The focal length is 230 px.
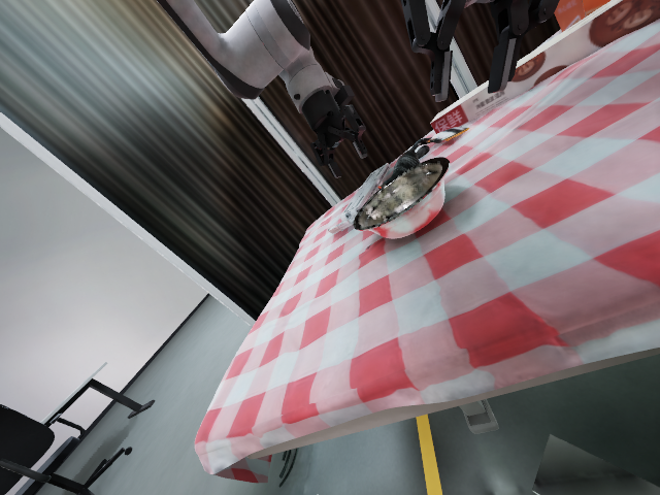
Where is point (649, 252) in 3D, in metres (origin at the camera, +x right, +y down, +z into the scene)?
(0.152, 0.002, 0.107)

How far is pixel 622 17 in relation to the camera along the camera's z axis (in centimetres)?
26.8

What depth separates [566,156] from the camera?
0.639ft

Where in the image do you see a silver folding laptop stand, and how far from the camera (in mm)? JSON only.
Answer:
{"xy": [382, 172], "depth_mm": 569}

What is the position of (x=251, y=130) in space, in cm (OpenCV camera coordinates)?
(-25.7, -38.1, 73.4)

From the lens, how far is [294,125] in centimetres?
74.9

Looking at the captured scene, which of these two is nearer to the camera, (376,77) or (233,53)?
(233,53)

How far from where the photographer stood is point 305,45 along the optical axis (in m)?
0.422

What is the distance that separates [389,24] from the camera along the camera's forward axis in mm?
588

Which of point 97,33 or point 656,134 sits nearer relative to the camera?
point 656,134

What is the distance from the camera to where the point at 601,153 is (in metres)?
0.171

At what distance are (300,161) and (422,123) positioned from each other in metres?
0.406

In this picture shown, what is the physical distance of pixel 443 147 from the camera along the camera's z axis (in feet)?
1.403

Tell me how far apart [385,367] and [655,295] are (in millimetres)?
136

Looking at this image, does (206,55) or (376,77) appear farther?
(376,77)

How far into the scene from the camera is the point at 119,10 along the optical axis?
23.62 inches

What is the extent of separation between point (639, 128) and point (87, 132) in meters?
0.971

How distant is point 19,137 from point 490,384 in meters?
0.962
